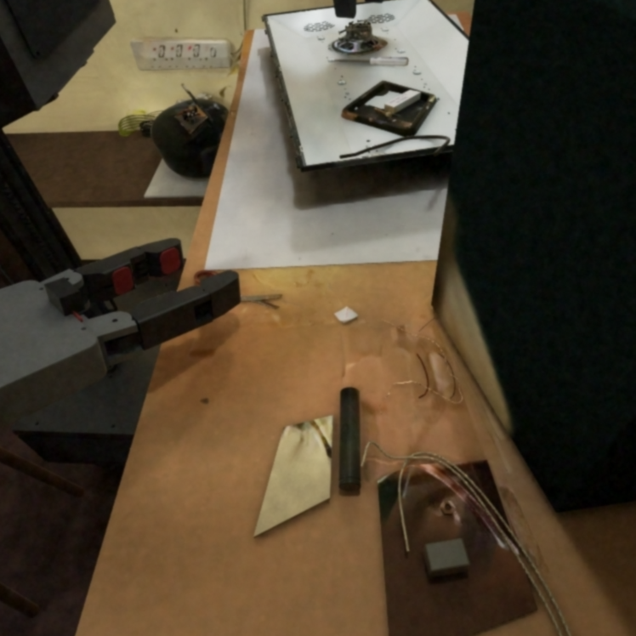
What depth would a depth sensor at the camera report for the black tray near (x=400, y=123), in inches? Round it. Answer in JSON. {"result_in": 35}
In this image, is the power strip near (x=197, y=56) over 130 inches away from the camera? Answer in JSON. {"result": false}
What depth would a depth sensor at the camera report for the silver speaker near (x=367, y=42), in inches? Round it. Answer in JSON. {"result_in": 44}
How far from the camera would you say the television back cabinet near (x=292, y=134) is, in inches? Round it. Answer in JSON. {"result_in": 32}
Depth difference? the cream angular plate near (x=296, y=456) vs. the spot at pixel (x=242, y=612). Measure in inches. Round it. Answer in JSON. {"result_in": 3}
